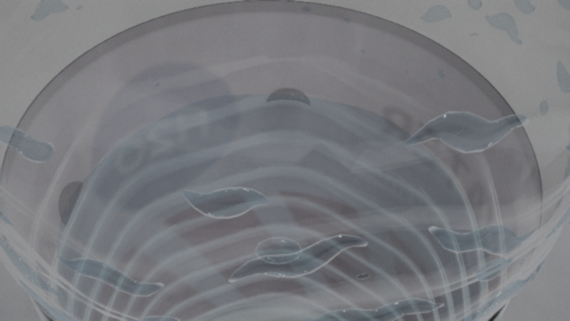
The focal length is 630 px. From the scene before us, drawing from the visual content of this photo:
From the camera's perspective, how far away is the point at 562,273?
0.22m

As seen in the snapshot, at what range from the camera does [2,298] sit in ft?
0.67

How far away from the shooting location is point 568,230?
0.23 meters

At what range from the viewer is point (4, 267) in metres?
0.21

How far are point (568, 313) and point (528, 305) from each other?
0.01 m

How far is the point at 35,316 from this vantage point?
20.1cm

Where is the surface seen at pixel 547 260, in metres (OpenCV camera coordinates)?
(0.092, 0.035, 0.220)

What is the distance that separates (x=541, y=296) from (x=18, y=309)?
172 mm

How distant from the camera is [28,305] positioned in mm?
203

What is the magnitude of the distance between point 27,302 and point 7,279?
0.041 feet

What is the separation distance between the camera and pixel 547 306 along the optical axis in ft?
0.68

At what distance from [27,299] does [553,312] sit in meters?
0.17

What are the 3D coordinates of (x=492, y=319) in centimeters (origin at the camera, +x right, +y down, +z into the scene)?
(2.0, 1.5, 6.1)

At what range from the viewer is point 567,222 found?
23.2 cm

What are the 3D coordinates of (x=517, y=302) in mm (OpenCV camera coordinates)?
(77, 47, 208)

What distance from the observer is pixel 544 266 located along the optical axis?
219 mm
